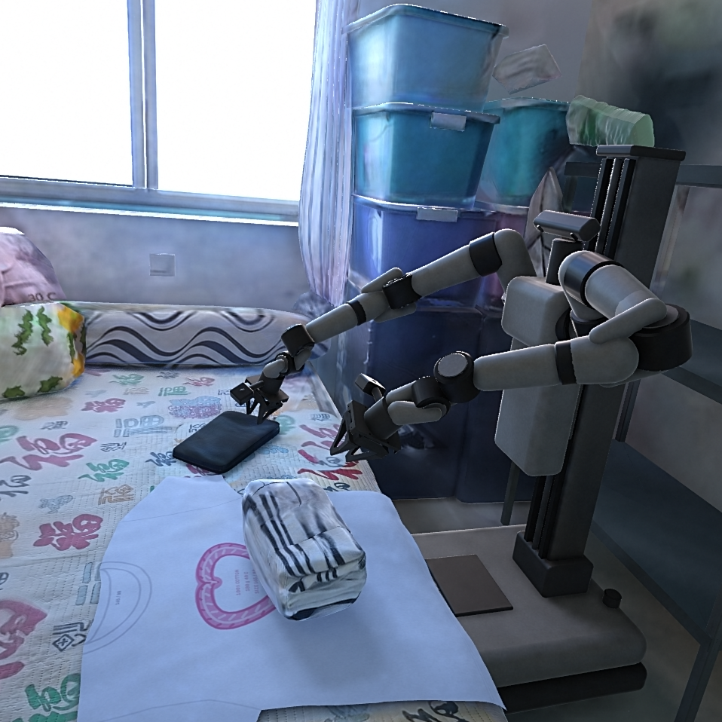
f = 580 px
distance between the teal storage box at (439, 150) and the striped cloth at (301, 587) - 1.39 meters.
deeper object, the teal storage box at (439, 150) vs the black rectangular slab at (227, 451) - The teal storage box.
camera-to-striped cloth at (301, 587) distance - 0.92 meters.
the spot at (500, 677) distance from viewpoint - 1.22 meters.
the spot at (420, 350) z-depth - 1.95 meters.
